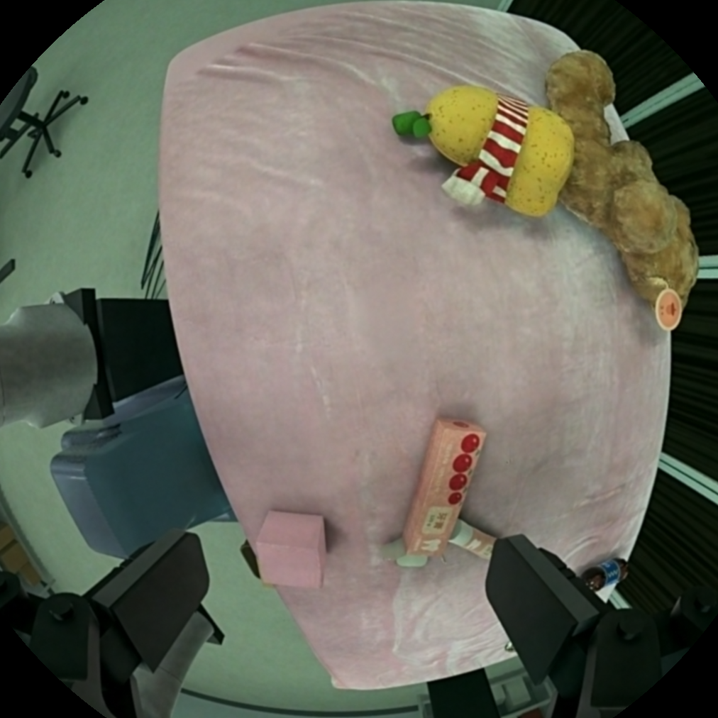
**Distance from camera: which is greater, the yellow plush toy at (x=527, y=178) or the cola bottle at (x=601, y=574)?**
the cola bottle

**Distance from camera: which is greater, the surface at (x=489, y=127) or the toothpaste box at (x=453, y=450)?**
the toothpaste box at (x=453, y=450)

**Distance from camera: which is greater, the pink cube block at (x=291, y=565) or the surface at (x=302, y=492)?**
the surface at (x=302, y=492)

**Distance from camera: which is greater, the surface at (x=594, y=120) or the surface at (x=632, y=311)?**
the surface at (x=632, y=311)

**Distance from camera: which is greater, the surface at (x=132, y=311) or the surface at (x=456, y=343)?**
the surface at (x=132, y=311)

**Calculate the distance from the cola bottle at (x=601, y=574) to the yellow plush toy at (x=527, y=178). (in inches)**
25.8 inches

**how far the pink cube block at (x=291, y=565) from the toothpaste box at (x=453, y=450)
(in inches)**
8.6 inches

